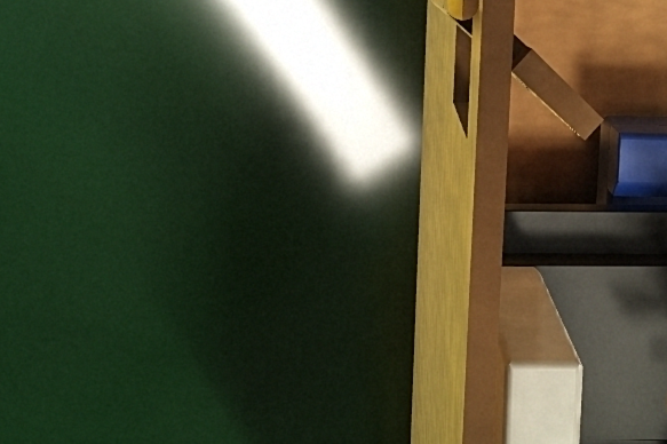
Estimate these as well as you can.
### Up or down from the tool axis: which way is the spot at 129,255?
down

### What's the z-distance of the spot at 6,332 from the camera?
19.2 cm

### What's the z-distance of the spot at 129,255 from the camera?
19.1 cm

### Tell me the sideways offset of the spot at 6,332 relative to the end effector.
left 6.7 cm

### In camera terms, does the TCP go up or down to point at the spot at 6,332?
down

